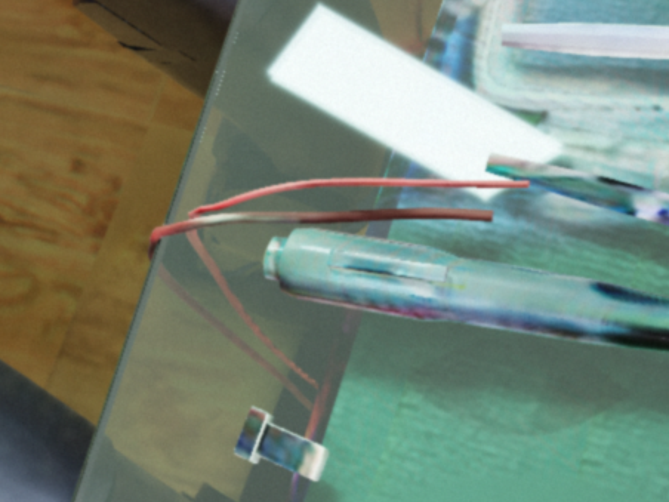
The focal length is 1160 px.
[request] Estimate how far from the lens the small blue-white connector located at 308,453 is. In meters, please.
[reply] ~0.277 metres
[request] How far away from the viewer does the surface at 464,185 sit (meters)?
[reply] ~0.289 metres
[request] Can you tell how far the surface at 665,194 is from the camera (meters)?
[reply] ~0.277 metres
[request] I need the actual distance from the surface at 665,194 to the small blue-white connector located at 308,453, not the on-screen one. In meters, please.
[reply] ~0.105 metres
[request] camera to the surface at 321,236 distance pls
In meters, please.
[reply] ~0.282 metres
